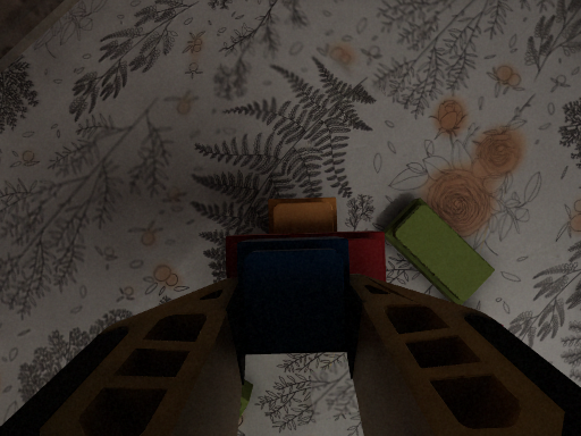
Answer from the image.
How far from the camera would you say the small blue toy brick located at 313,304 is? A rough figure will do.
Roughly 3 in.
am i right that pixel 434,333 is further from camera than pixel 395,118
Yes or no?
No.
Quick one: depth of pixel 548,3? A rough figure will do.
Roughly 8 in.
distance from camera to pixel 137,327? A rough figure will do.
Roughly 3 in.
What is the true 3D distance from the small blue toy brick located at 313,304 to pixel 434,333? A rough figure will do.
Roughly 1 in.
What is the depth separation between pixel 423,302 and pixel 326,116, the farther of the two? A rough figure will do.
Roughly 5 in.
